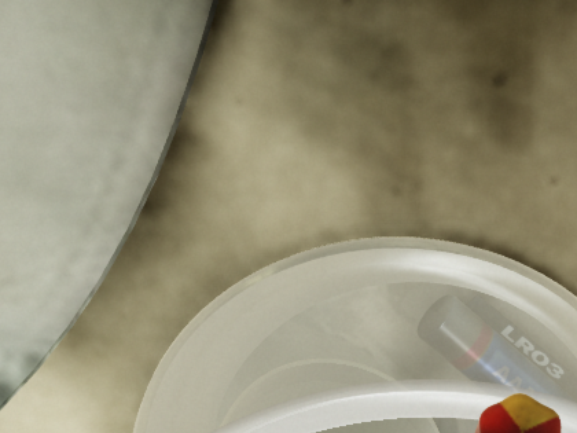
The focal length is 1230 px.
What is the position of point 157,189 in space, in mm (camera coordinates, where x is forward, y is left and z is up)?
(236, 24, 5)

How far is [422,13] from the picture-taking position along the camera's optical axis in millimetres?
220

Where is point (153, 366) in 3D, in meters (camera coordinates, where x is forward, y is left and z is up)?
(0.251, 0.027, -0.030)

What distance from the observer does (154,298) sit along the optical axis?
245 millimetres

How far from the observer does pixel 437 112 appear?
0.747 ft

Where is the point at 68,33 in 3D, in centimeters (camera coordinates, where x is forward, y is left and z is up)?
(17.3, 3.0, 2.5)

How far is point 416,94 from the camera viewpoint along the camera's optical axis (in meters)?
0.23

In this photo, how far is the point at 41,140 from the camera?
0.18 m

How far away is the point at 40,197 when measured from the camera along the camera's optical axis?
17.9 centimetres

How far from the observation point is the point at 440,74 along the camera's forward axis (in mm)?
225

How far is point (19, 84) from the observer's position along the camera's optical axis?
0.17 m

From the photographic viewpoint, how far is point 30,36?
0.17 m
